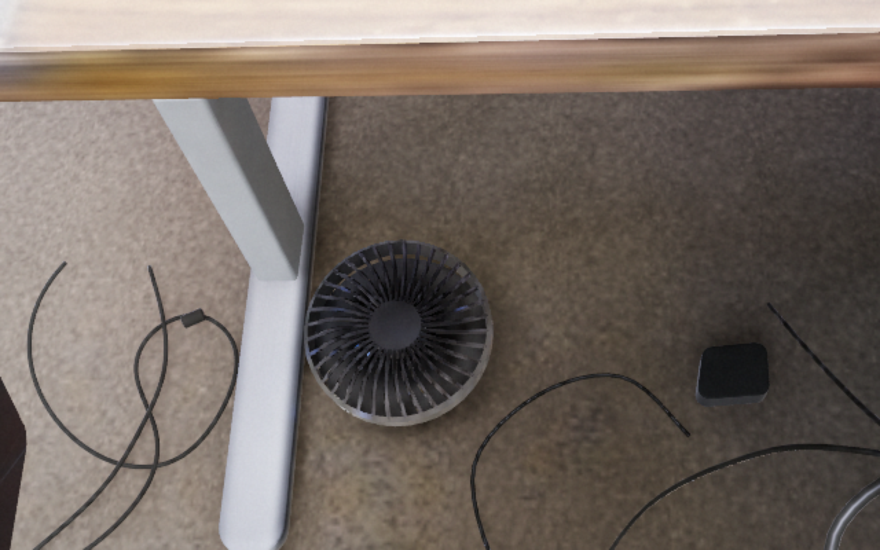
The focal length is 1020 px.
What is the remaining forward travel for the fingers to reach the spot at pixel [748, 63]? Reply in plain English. About 16.8 centimetres.
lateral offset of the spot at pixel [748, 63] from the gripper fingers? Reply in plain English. I'd say 7.7 centimetres to the right.
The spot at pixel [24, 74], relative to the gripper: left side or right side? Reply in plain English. I'm going with left.
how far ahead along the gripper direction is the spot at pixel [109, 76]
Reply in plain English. 18.5 centimetres from the fingertips.
